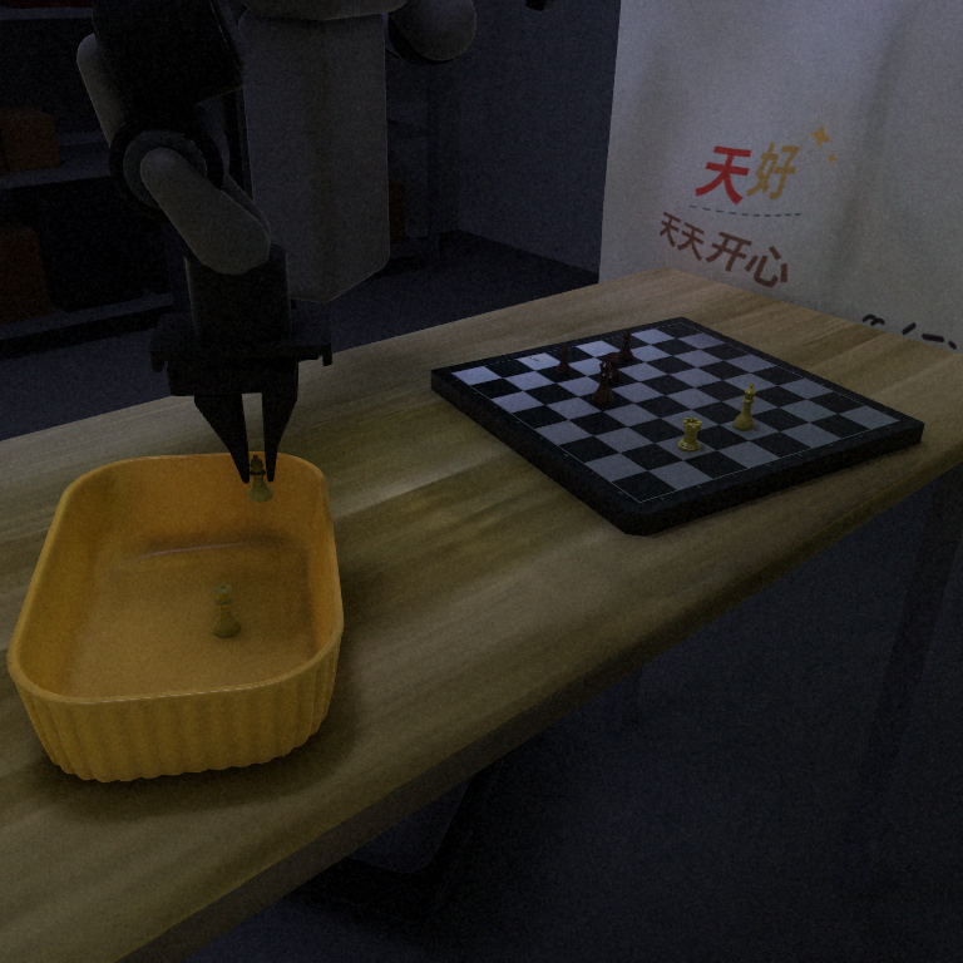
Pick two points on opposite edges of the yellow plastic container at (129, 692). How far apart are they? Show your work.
Actual span ≈ 17.0 cm
Edge pixels: (12, 633), (341, 594)
Span in the image = √((341 − 12)² + (633 − 594)²) = 331 px
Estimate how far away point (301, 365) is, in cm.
102.6
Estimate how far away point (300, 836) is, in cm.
48.8
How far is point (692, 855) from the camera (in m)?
1.406
